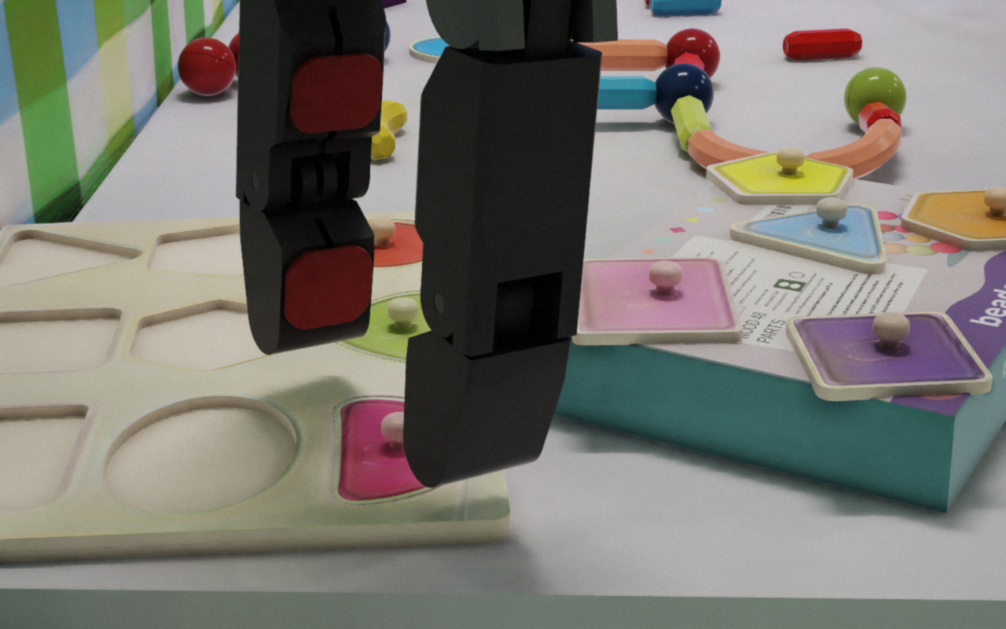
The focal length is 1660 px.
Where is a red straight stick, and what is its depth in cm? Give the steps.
Pixel: (802, 49)
Edges: (782, 46), (862, 42)
Size in the image = sqrt((862 - 782)^2 + (46 - 42)^2) = 80 px
Physical size ≈ 5.3 cm
Distance from the camera = focal length * physical size / size in the image = 1660 * 5.3 / 80 = 110.0 cm
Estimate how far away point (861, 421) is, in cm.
56.5
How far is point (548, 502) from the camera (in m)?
0.57
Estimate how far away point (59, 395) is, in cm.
62.4
